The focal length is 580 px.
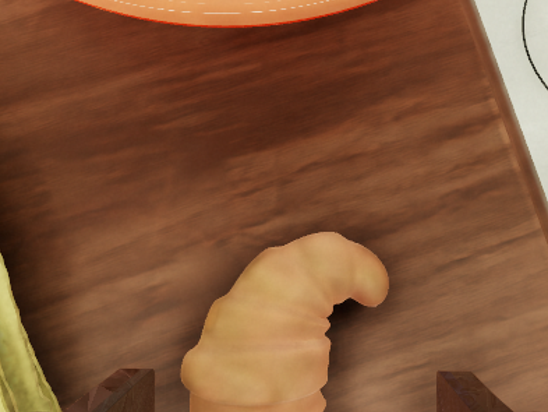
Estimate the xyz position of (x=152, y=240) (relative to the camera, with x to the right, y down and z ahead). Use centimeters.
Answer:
(-3.1, 0.9, 14.9)

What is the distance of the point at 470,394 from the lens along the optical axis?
0.358 feet

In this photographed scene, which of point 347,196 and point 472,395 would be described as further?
point 347,196

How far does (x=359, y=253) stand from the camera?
0.444 ft

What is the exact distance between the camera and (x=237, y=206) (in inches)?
5.85

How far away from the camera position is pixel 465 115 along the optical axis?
5.74 inches

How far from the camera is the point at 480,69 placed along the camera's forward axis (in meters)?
0.146

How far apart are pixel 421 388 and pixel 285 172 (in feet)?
0.212

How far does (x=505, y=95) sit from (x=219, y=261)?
0.087 metres

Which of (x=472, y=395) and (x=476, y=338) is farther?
(x=476, y=338)

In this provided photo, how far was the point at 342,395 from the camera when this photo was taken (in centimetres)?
14.6

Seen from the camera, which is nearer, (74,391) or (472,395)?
(472,395)

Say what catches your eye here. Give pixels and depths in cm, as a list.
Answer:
- toy croissant (243,354): 12.3 cm

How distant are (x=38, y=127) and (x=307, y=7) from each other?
82 mm

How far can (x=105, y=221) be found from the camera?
5.91 inches

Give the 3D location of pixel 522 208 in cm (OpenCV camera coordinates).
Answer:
(6.4, 0.1, 14.5)

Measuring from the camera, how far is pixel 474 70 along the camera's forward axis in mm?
146

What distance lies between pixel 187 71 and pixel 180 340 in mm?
68
